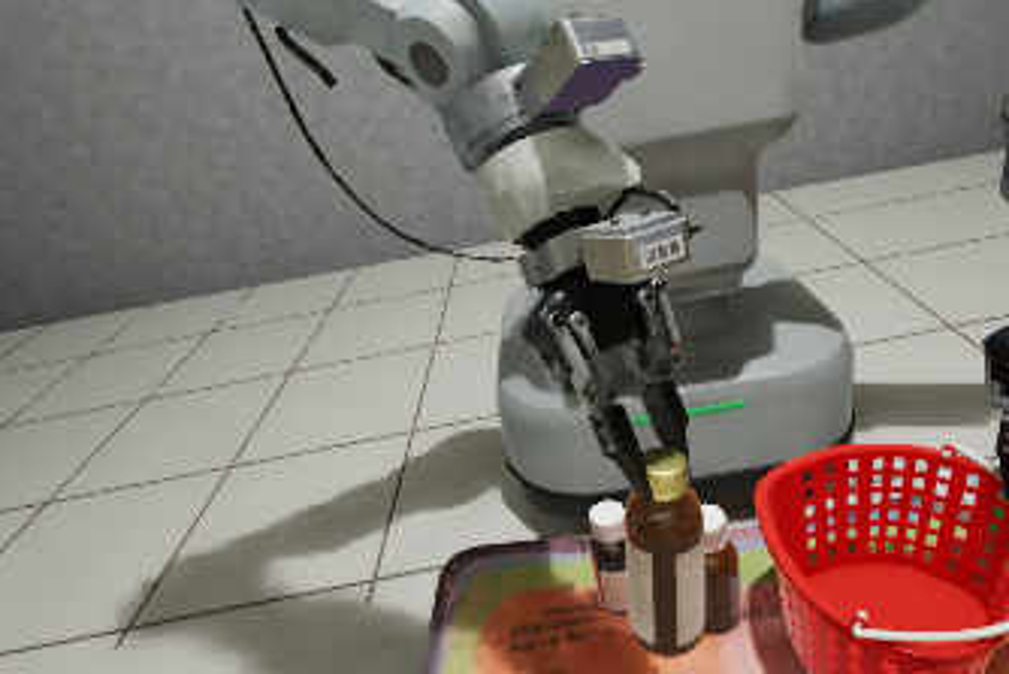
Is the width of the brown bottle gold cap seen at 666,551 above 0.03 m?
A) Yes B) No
A
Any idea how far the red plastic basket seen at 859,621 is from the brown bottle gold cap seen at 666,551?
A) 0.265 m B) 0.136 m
B
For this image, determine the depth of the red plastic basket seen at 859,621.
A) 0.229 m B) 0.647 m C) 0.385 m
C
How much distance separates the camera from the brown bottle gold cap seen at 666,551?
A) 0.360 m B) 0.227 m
A
